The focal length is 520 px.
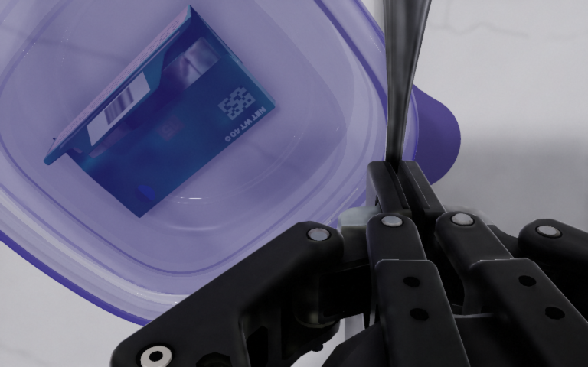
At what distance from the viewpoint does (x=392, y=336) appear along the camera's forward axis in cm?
8.4

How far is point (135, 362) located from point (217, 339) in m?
0.014

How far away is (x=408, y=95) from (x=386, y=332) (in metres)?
0.086

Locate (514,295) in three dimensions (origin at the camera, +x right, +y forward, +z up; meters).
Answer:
(0.039, 0.093, -0.020)

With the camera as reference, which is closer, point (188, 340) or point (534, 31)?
point (188, 340)

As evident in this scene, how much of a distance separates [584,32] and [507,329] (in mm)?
202

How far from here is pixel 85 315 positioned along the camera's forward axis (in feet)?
1.000

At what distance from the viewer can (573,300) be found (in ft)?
0.406

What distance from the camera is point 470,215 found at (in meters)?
0.127

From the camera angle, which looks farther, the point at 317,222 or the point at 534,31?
the point at 534,31

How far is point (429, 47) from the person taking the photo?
24.1cm

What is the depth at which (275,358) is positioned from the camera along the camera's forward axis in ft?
0.362

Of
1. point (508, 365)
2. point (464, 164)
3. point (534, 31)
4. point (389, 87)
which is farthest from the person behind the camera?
point (464, 164)

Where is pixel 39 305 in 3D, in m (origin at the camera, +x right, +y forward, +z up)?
(-0.147, 0.300, -0.070)

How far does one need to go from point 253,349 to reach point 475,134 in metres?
0.191

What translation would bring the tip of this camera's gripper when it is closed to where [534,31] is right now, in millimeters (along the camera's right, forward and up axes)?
(80, 69, 72)

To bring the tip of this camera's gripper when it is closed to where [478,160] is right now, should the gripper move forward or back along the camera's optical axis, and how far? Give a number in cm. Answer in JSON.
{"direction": "forward", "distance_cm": 9.8}

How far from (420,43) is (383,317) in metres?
0.088

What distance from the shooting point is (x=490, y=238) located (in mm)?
117

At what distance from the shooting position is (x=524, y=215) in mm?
285

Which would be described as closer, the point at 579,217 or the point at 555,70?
the point at 555,70

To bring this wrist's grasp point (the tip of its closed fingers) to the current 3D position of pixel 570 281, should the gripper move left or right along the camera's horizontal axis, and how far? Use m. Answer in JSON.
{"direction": "right", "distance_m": 0.036}

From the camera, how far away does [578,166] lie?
0.272 meters

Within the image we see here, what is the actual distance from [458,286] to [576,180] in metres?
0.188

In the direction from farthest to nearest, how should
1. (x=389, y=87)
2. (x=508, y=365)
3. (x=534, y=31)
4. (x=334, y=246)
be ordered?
(x=534, y=31)
(x=389, y=87)
(x=334, y=246)
(x=508, y=365)

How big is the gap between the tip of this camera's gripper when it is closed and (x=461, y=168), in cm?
11.5

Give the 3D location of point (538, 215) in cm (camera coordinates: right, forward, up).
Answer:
(13.4, 28.5, -1.8)
